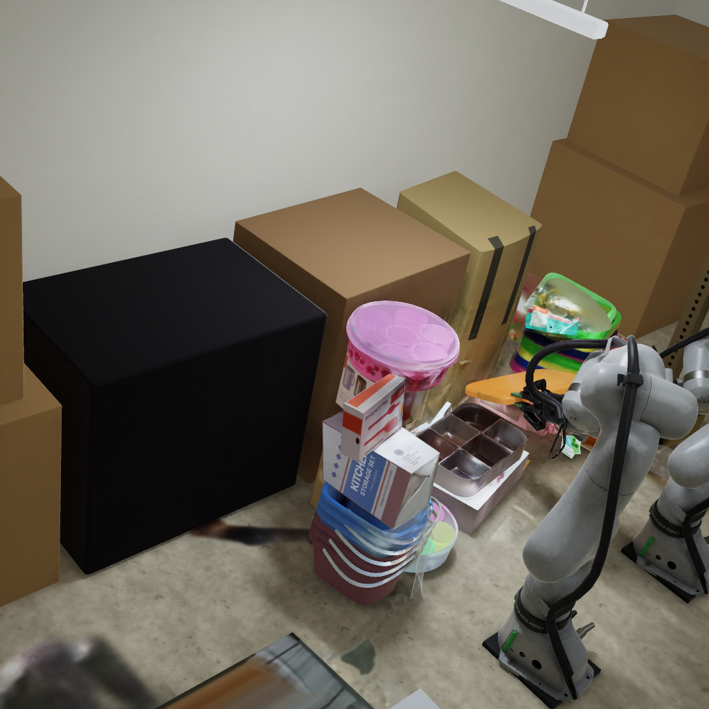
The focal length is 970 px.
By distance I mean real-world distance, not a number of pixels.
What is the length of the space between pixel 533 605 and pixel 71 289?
1.190 m

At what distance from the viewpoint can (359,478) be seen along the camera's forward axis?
207.0 cm

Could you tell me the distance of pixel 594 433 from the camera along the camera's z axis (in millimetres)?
2276

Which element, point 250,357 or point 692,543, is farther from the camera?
point 692,543

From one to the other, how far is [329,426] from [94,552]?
57.1 cm

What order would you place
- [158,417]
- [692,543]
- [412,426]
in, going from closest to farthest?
[158,417] → [692,543] → [412,426]

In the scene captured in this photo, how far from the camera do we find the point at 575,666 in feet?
6.753

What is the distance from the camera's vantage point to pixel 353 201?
8.615 ft

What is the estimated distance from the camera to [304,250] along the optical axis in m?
2.341

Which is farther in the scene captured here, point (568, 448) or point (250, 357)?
point (568, 448)

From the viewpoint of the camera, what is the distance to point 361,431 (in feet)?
6.387

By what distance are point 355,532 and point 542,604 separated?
41.6 centimetres

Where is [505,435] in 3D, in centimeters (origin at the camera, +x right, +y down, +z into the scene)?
(41.0, 22.0, 263.4)

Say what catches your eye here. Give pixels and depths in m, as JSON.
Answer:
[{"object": "plastic baskets", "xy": [339, 525], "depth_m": 2.102}]

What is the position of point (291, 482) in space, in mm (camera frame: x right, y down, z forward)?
(-160, 322, 2450)

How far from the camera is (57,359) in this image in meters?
1.919

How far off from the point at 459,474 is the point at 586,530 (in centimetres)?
64.4

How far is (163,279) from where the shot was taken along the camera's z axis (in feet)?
7.190
